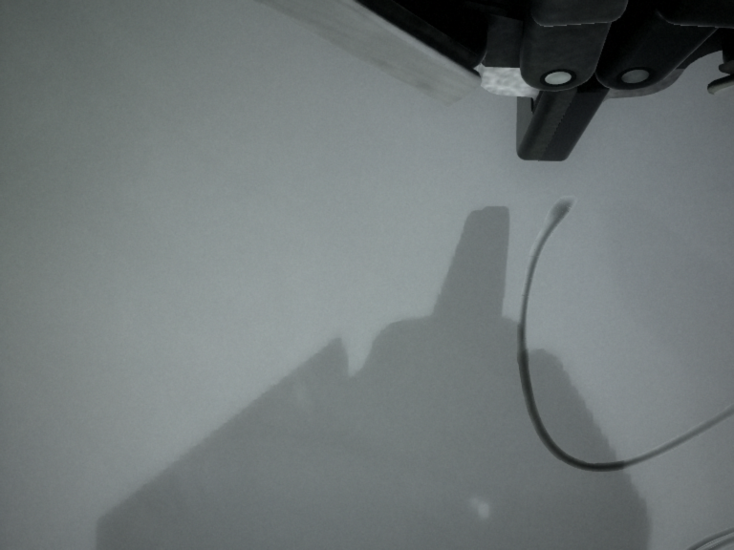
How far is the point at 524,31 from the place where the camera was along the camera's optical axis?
0.113 metres

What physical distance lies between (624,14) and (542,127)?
0.120 feet

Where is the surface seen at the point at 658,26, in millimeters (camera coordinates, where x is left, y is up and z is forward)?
(-41, 35, 106)

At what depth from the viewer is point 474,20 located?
0.112 meters

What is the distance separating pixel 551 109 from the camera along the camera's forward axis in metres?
0.138

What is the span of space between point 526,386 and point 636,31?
10.7 centimetres

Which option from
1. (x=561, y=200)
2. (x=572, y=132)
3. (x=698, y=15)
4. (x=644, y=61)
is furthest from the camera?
(x=561, y=200)

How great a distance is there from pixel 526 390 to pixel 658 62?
0.100 m

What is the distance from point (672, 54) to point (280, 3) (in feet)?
0.195

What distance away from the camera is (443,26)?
108mm

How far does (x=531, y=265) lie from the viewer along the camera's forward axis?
0.194 metres

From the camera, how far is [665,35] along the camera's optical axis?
0.355 ft

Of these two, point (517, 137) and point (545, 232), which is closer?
point (517, 137)

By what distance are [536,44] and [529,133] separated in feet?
0.132

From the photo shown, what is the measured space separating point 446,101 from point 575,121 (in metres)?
0.032

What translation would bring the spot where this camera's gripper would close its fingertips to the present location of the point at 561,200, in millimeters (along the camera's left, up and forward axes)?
(-11, -14, 25)

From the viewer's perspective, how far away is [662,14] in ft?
0.326

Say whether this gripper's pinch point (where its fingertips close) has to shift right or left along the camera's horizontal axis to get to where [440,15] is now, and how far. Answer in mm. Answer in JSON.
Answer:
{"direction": "left", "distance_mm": 28}

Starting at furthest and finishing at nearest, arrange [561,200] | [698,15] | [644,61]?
[561,200] > [644,61] > [698,15]

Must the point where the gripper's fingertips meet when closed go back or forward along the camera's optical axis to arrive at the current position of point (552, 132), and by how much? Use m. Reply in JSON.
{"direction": "back", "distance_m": 0.020}

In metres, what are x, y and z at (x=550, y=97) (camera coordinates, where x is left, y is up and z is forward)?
(-0.032, 0.031, 0.134)

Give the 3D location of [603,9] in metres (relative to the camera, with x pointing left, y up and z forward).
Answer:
(-0.030, 0.034, 0.096)

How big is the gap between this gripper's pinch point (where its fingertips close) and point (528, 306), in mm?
49

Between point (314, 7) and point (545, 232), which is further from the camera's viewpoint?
point (545, 232)

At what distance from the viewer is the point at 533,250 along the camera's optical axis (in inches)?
7.62

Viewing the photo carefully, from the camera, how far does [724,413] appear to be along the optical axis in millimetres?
193
